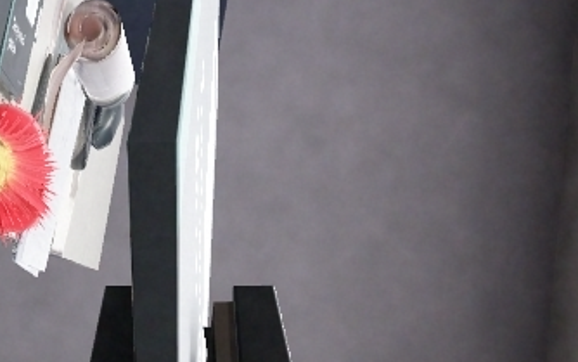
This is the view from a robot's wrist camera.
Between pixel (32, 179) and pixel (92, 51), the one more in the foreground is pixel (32, 179).
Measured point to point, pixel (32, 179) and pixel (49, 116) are 29 cm apart.
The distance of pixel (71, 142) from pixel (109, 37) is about 20 cm.
